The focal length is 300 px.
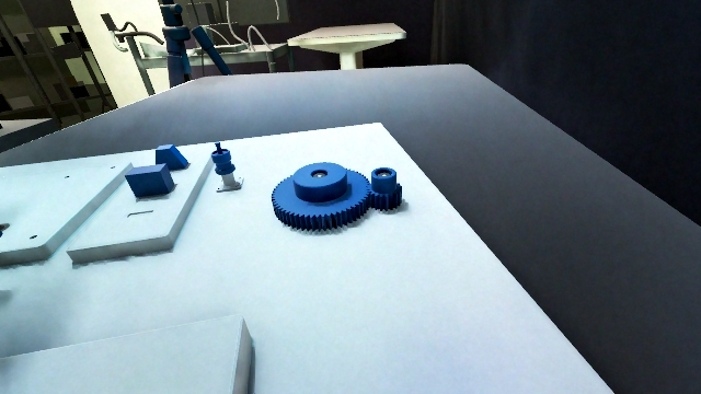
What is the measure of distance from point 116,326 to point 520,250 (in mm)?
188

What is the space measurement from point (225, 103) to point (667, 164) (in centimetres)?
78.6

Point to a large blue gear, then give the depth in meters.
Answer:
[328, 199], 0.177 meters

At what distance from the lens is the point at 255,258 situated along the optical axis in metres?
0.154

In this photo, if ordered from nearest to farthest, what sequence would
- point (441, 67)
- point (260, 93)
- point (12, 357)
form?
point (12, 357)
point (260, 93)
point (441, 67)

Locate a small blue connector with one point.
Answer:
(217, 155)

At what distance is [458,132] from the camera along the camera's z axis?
0.999 ft

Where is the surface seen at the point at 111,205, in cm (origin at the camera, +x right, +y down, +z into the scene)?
(-15.1, 0.5, 19.2)

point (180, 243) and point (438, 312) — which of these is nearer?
point (438, 312)

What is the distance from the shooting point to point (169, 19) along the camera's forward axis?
0.615 meters

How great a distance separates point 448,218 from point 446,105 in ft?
0.856

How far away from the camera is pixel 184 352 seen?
3.84 inches

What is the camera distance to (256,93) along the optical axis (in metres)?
0.522

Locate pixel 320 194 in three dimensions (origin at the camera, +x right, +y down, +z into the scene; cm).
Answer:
(-1.7, -0.2, 17.4)

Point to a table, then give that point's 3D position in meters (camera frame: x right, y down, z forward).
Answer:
[323,41], at (-0.135, -0.788, 1.533)

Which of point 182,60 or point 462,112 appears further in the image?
point 182,60

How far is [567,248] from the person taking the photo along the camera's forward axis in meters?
0.156

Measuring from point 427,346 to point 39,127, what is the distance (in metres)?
0.617

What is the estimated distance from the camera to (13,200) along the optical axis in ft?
0.673

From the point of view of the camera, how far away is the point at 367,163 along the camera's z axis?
24.1 cm
